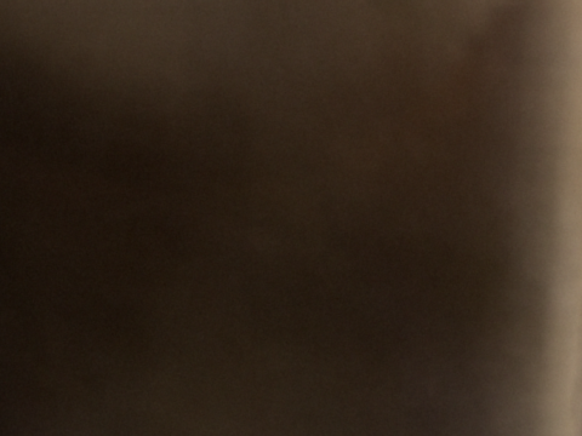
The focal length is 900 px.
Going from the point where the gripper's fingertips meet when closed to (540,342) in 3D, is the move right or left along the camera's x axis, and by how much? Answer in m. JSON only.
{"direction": "right", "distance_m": 0.019}

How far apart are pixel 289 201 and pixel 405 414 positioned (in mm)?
18

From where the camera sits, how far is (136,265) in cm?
6.7

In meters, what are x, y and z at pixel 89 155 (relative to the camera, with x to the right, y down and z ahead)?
(-0.014, -0.004, 0.065)

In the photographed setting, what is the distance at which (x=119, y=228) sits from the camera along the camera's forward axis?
0.217 feet

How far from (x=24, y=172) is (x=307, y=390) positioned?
2.6 cm

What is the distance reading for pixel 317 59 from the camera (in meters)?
0.056

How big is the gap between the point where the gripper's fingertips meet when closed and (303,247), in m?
0.023

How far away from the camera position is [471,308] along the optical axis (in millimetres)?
60

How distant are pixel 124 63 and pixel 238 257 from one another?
0.015 meters

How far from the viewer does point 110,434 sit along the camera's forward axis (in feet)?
0.244

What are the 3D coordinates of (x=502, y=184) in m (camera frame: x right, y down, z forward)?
(0.013, -0.002, 0.056)

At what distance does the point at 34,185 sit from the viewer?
0.067 m

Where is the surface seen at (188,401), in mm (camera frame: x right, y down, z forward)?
(-8, 14, 70)

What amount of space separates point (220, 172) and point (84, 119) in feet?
0.034

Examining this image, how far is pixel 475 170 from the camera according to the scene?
0.056 metres

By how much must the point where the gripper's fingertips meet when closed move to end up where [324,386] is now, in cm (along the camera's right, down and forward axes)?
(0.5, 0.5, -1.9)

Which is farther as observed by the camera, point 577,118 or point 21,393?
point 21,393

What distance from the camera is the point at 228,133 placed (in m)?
0.060

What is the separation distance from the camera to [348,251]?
6.1cm
